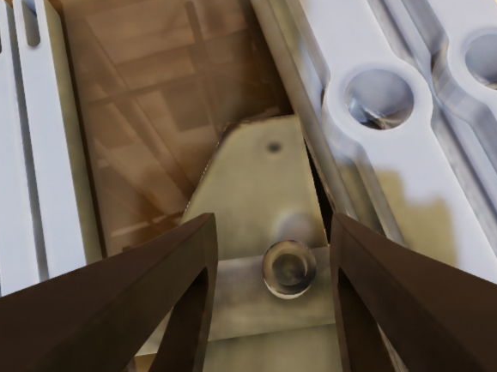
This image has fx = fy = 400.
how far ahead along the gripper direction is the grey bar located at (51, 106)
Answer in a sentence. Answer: Measured along the approach axis, the fingertips are short of the grey bar located at (51, 106) by 70 mm.
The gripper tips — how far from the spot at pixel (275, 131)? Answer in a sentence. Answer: The separation between the fingertips and the spot at pixel (275, 131) measures 53 mm.
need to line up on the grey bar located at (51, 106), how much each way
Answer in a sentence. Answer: The gripper is lined up with the grey bar located at (51, 106) once it moves 90 mm to the left and 13 mm up.
